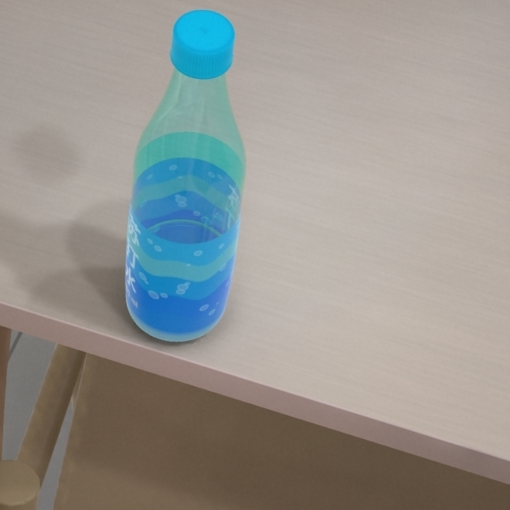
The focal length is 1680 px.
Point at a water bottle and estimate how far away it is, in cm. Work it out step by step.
Pixel: (172, 244)
Endpoints: (130, 199), (240, 211)
Size in pixels = sqrt((240 - 130)^2 + (211 - 199)^2) = 111 px
Real size: about 5.8 cm
Distance = focal length * real size / size in pixels = 1680 * 5.8 / 111 = 87.8 cm
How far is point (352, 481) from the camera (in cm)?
127.1
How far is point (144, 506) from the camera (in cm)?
124.9
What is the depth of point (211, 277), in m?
0.906
